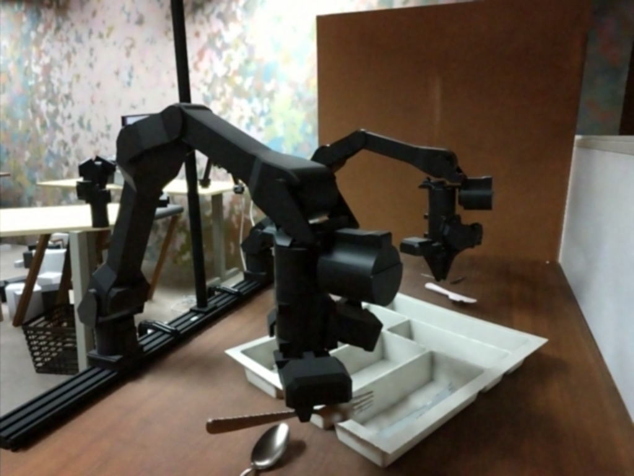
Depth estimate for point (355, 335), please. Tell me briefly.
=> Point (355, 335) sits about 487 millimetres away.
Quick one: point (141, 389) nearer the lens than the silver spoon seen at (267, 449)?
=> Nope
Say whether point (495, 401) is located less than 400 millimetres from the camera that shot this.
=> Nope
how far behind point (129, 289), depth-wise, is point (4, 411)? Tell me briefly.
=> 1238 millimetres behind.
How much distance separates the camera from point (555, 48)? Tell me briefly.
=> Estimated at 1322 millimetres.
dist point (355, 335) to the silver spoon seen at (267, 449)? Tell me briefly.
=> approx 211 millimetres
